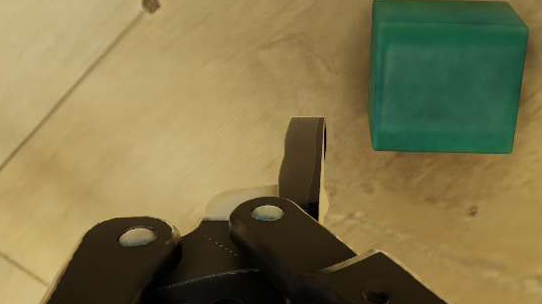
depth of the green block at (476, 62)
20.6 cm

What width must the gripper clear to close on the green block at (476, 62)?
4.1 cm

